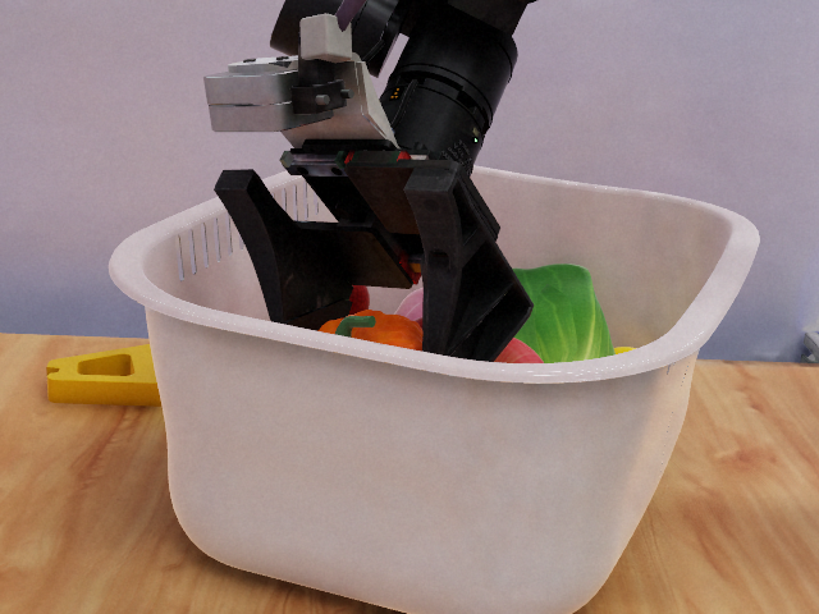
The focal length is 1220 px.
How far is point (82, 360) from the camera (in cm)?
79.3
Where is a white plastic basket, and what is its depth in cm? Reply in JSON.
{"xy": [557, 443], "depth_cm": 51.4}
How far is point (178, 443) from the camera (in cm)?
58.2
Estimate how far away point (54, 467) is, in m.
0.689
